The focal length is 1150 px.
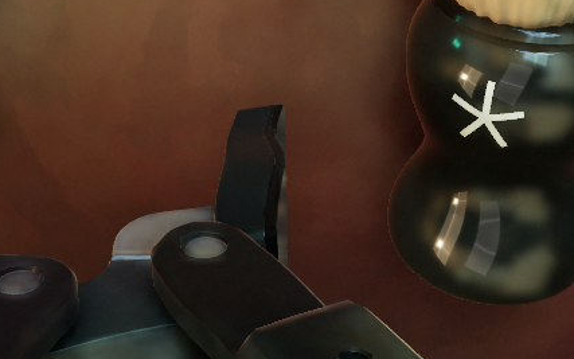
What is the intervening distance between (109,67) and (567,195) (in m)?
0.079

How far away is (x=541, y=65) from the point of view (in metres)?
0.156

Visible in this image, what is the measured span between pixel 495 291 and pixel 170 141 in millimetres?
65

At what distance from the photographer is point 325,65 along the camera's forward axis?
196mm

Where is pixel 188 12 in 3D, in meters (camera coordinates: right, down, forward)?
(-0.016, -0.028, 0.191)

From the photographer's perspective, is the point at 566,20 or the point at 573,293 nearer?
the point at 566,20

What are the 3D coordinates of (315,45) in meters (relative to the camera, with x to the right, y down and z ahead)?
(0.005, -0.023, 0.194)

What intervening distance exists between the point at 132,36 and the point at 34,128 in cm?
2.6

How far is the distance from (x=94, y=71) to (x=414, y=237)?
0.062 m

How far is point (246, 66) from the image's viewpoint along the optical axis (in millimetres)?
197

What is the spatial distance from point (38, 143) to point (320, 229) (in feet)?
0.175

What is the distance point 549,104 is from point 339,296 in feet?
0.262

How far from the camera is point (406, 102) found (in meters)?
0.200

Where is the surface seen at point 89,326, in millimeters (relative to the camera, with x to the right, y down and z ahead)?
(-20, 15, 120)

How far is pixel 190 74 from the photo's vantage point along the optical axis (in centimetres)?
19.8

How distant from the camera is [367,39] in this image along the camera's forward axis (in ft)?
0.634

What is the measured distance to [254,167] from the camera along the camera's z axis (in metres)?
0.143

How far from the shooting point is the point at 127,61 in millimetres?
196

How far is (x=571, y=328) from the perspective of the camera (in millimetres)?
230
